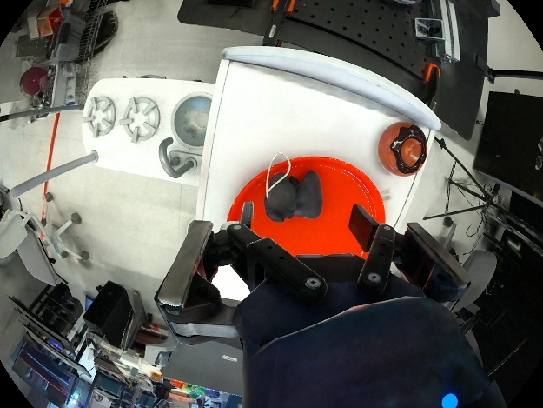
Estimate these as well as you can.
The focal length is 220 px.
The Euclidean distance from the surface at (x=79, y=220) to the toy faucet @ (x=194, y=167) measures 1.348 m.
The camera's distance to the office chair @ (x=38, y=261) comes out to 0.762 m.
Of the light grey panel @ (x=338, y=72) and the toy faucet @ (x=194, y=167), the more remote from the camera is the toy faucet.
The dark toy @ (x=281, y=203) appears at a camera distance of 0.185 m.
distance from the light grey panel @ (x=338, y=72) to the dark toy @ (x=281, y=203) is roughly 0.120 m
